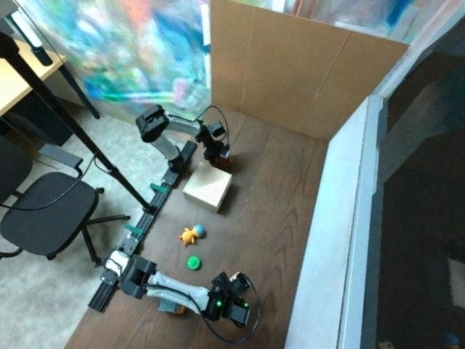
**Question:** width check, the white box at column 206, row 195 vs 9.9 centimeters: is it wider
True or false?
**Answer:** true

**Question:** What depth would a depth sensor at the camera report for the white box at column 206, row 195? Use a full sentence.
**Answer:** In this image, the depth of the white box at column 206, row 195 is roughly 100.6 centimeters.

